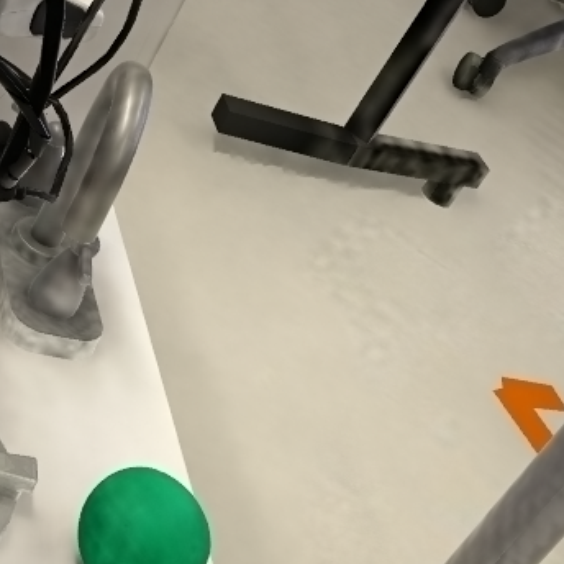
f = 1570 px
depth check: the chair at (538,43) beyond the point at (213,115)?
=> Yes
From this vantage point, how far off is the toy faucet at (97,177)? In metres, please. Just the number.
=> 0.795
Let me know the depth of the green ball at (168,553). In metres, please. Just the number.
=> 0.728
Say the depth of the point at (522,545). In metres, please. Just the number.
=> 0.547
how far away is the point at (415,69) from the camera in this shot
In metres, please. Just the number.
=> 2.093
